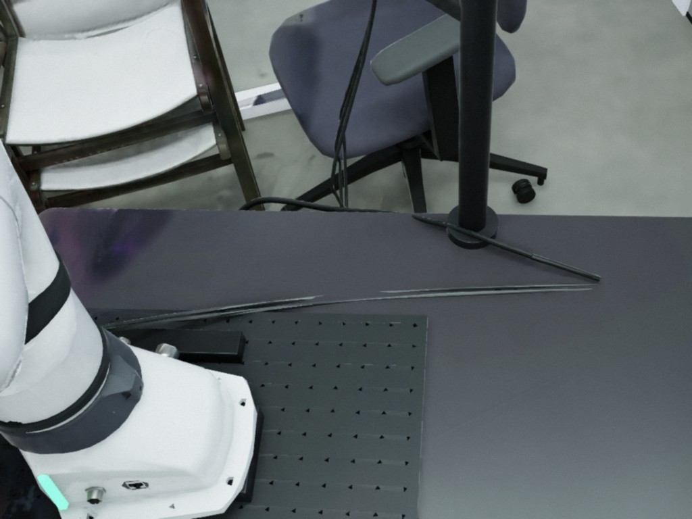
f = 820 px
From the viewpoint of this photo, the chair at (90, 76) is 1890 millimeters away.
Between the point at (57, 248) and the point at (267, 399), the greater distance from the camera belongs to the point at (57, 248).
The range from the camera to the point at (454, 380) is 848 millimeters.
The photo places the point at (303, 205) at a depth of 1013 millimeters.
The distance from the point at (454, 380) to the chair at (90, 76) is 1369 millimeters.
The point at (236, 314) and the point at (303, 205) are 179 millimeters apart.
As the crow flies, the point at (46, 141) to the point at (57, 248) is 800 millimeters.
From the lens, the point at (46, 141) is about 1720 millimeters away.
